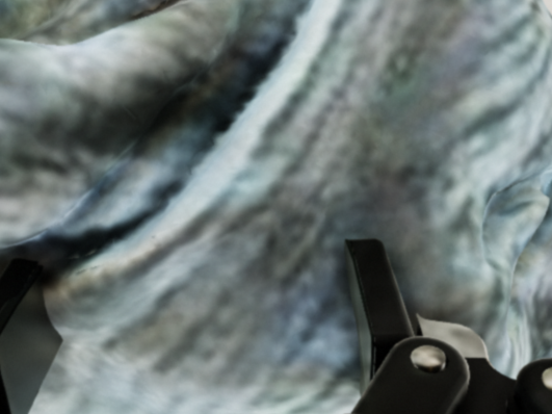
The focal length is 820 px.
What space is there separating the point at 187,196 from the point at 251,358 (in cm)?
3.5

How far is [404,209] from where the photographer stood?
16.4 centimetres

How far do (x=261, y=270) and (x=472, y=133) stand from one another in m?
0.049

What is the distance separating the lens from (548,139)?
175 millimetres

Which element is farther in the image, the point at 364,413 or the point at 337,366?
the point at 337,366

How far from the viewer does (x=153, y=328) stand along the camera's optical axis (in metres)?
0.162

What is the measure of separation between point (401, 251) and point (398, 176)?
0.60 inches

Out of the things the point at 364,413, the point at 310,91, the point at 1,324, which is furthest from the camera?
the point at 310,91

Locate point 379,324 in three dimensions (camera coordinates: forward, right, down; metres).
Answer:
(0.136, 0.017, 0.019)

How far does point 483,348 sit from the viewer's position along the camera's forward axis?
0.135 metres

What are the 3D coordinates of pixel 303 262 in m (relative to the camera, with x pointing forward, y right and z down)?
(0.161, 0.005, 0.011)

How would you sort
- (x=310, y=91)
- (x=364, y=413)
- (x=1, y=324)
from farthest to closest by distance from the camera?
(x=310, y=91)
(x=1, y=324)
(x=364, y=413)

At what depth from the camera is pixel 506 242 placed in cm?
16.9

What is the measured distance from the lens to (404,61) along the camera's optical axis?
16.7 cm

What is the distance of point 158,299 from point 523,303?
0.270ft

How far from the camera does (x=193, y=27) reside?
0.159 meters

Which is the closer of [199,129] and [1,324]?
[1,324]

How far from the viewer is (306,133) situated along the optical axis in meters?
0.156

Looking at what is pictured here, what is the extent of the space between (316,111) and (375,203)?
0.077 ft

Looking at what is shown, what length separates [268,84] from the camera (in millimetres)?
161

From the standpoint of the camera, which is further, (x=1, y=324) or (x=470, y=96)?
(x=470, y=96)

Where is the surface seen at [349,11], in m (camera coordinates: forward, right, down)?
(0.161, 0.015, -0.038)
